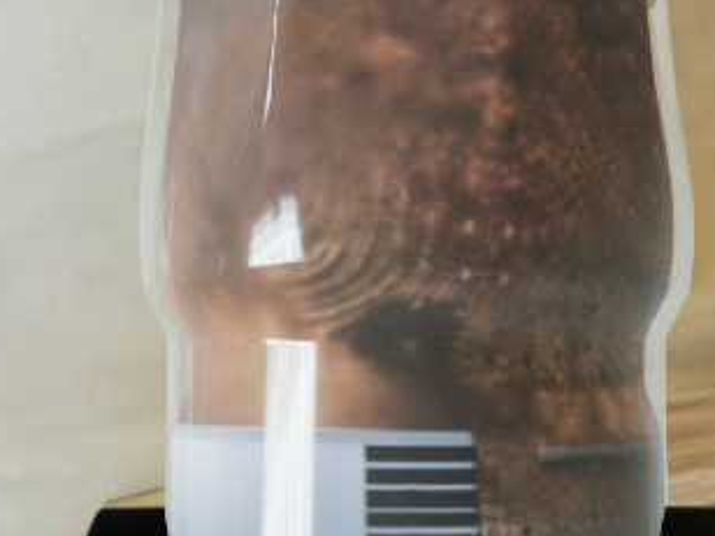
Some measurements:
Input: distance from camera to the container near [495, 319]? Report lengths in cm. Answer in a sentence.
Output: From the viewpoint of this photo, the container near [495, 319] is 10.0 centimeters away.
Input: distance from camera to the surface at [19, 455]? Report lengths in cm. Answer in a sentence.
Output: From the viewpoint of this photo, the surface at [19, 455] is 35.0 centimeters away.
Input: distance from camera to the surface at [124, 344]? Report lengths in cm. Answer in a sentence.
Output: From the viewpoint of this photo, the surface at [124, 344] is 33.3 centimeters away.
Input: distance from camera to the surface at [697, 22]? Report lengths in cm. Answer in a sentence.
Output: From the viewpoint of this photo, the surface at [697, 22] is 27.9 centimeters away.
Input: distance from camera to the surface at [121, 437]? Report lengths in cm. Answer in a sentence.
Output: From the viewpoint of this photo, the surface at [121, 437] is 34.3 centimeters away.
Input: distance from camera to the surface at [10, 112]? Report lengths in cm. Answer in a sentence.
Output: From the viewpoint of this photo, the surface at [10, 112] is 31.8 centimeters away.
